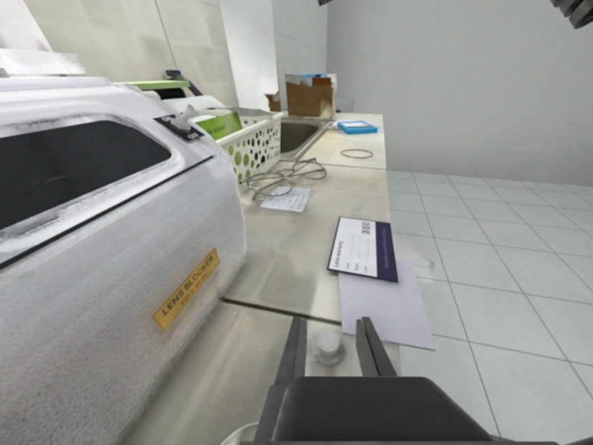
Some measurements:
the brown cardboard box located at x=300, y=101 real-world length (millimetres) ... 179
